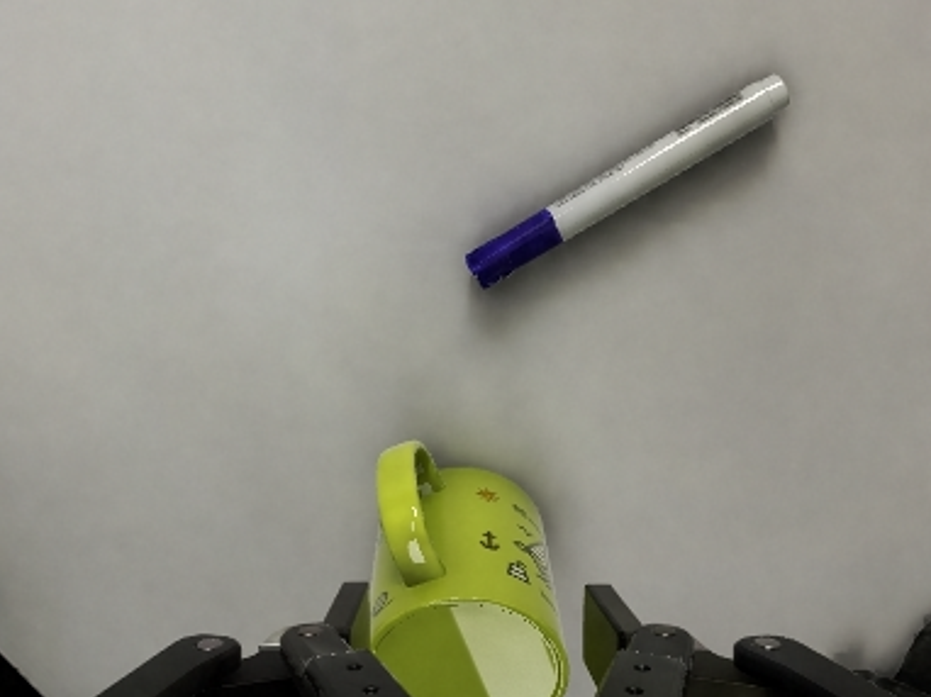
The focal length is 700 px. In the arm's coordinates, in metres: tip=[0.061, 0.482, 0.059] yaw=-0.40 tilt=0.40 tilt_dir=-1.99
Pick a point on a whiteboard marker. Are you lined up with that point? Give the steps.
Whiteboard marker: pixel (654, 169)
Where the gripper would land: (464, 386)
Error right in the picture ≈ 0.069 m
Error up in the picture ≈ 0.098 m
Picture right, in the arm's axes = (cos(yaw), sin(yaw)) = (cos(-0.40), sin(-0.40)) = (0.921, -0.389)
Picture up, in the arm's axes = (-sin(yaw), cos(yaw)) = (0.389, 0.921)
Move = error right × picture right + error up × picture up = 0.069 × (0.921, -0.389) + 0.098 × (0.389, 0.921) = (0.102, 0.063) m
Target = tip + move = (0.061, 0.482) + (0.102, 0.063) = (0.163, 0.545) m
Length of the move = √(0.102² + 0.063²) = 0.120 m
Lined up (within 0.02 m)? 0.120 ≥ 0.02, so no
